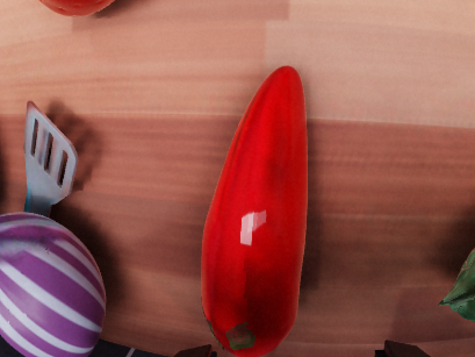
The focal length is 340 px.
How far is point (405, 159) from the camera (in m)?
0.10
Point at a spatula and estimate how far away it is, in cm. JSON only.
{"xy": [50, 193], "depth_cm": 11.0}
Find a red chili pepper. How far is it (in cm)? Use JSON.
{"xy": [263, 228], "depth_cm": 8.1}
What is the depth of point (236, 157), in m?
0.08
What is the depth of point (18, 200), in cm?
11.9
